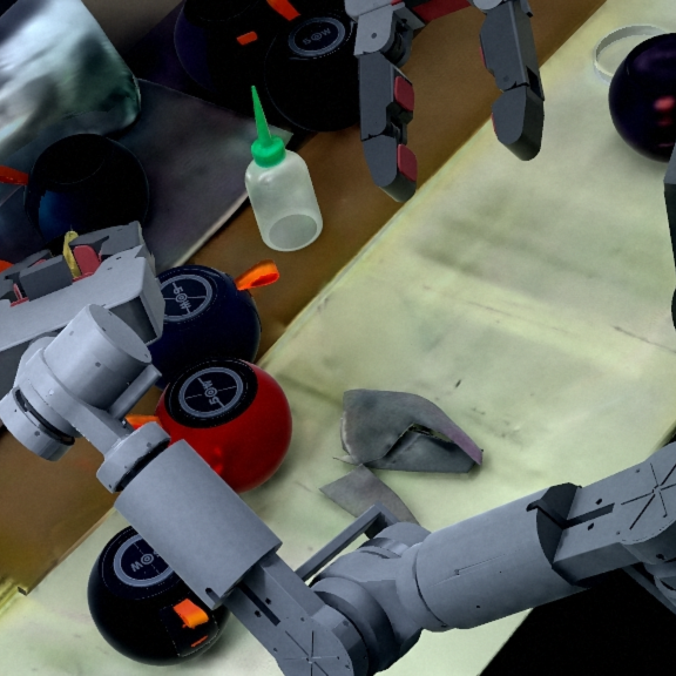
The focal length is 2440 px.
* **the translucent squeeze bottle at (289, 220) grasp width:** 0.07 meters
* **the translucent squeeze bottle at (289, 220) depth estimate:** 2.48 meters
